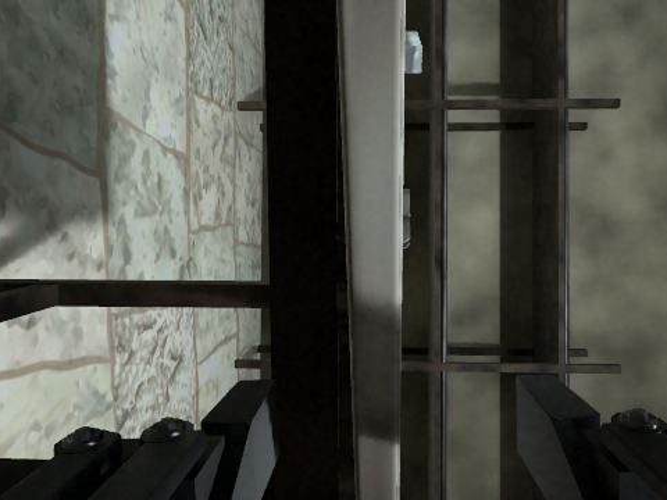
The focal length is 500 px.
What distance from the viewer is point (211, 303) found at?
0.857m

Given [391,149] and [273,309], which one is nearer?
[391,149]

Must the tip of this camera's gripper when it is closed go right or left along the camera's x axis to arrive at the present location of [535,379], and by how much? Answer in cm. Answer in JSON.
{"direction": "right", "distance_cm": 2.6}

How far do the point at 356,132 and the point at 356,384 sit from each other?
39 mm

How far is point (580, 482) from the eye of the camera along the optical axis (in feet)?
0.212

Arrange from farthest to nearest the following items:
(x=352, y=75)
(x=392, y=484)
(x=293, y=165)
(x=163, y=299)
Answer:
(x=163, y=299) > (x=293, y=165) > (x=392, y=484) > (x=352, y=75)

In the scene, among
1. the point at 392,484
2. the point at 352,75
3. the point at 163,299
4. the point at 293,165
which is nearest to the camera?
the point at 352,75

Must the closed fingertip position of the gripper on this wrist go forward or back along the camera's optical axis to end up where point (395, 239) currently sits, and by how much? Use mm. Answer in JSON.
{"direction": "back", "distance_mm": 26}

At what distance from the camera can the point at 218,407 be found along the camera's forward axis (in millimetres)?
84

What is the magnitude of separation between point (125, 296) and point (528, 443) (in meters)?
0.877

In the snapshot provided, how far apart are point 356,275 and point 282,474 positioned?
0.582ft

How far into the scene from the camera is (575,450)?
69 millimetres

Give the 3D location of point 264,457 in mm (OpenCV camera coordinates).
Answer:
(-11, 35, 86)

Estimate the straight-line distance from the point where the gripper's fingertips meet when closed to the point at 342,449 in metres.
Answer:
0.053

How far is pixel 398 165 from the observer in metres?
0.063

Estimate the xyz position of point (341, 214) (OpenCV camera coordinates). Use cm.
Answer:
(0.2, -1.0, 13.3)

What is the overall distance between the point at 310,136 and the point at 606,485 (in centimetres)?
16.7

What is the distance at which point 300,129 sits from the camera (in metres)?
0.204

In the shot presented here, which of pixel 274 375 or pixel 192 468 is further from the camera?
pixel 274 375

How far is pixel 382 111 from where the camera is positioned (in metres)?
0.061

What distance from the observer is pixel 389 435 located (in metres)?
0.082

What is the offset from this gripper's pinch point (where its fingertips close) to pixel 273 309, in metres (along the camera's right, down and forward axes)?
(-0.037, -0.007, 0.119)

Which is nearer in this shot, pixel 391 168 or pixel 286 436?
pixel 391 168

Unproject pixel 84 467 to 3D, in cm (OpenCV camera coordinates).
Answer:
(-2.9, 2.5, 6.1)

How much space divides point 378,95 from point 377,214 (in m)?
0.015

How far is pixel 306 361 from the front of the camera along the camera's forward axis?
0.699ft
